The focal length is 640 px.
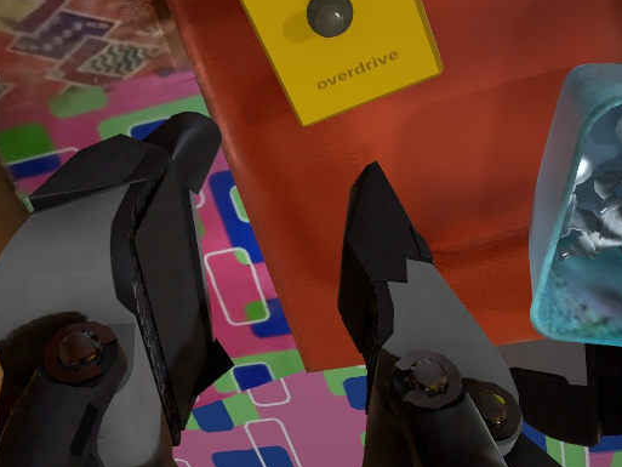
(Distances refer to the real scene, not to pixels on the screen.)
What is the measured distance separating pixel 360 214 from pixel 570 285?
199 millimetres

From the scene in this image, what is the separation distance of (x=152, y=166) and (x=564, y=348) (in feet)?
3.361

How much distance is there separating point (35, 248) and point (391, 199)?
63 mm

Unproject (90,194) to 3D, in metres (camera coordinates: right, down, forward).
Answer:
(-0.031, -0.005, 0.088)

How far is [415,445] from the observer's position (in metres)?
0.080

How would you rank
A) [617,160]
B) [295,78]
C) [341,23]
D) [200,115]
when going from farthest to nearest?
1. [617,160]
2. [295,78]
3. [341,23]
4. [200,115]

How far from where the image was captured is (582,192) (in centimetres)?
29.2

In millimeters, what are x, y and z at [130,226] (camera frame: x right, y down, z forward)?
(-25, -1, 87)

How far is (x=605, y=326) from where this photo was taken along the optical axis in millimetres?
268

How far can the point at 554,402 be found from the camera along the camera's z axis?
109.0 centimetres

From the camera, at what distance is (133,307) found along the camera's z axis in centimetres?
8.6

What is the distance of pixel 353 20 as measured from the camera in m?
0.230

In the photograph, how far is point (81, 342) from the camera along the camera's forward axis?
0.077 m

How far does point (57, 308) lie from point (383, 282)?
0.051 m

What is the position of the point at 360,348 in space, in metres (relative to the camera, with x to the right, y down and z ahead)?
(0.009, 0.021, 0.120)

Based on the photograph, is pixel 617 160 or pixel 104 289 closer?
pixel 104 289

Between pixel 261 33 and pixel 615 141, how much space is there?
0.516ft

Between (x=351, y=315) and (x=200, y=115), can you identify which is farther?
(x=351, y=315)

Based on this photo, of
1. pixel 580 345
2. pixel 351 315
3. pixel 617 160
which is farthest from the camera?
pixel 580 345

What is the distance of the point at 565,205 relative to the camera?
0.230 m

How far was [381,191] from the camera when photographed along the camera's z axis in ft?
0.394

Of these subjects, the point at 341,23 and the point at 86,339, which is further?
the point at 341,23
